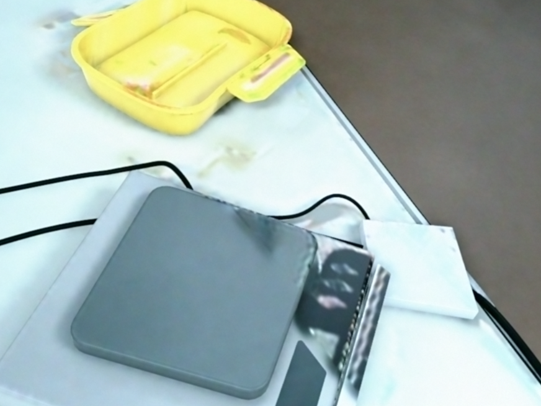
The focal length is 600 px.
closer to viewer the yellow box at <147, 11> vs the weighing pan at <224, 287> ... the weighing pan
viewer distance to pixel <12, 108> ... 49.9 centimetres
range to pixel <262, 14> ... 60.2 centimetres
